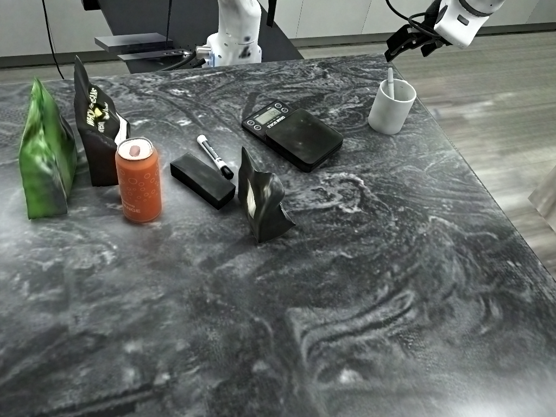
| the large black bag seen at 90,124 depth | 31.3 in |
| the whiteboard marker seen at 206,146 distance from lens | 38.0 in |
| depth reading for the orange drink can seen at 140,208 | 31.6 in |
